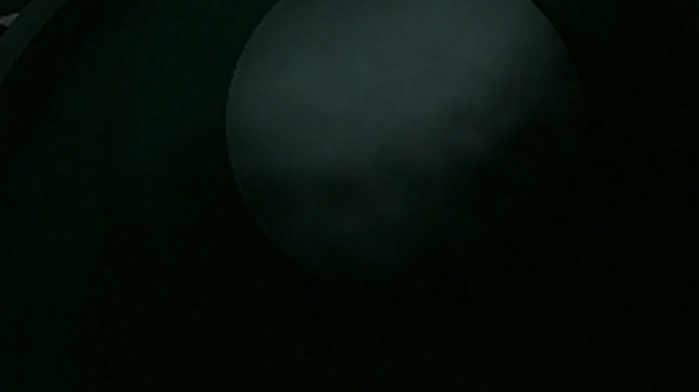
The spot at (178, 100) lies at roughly 18.4 centimetres from the camera.
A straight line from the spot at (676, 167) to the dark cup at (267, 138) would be 4.9 centimetres long.
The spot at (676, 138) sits 17.6 centimetres from the camera.
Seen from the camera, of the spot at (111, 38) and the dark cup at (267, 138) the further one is the dark cup at (267, 138).
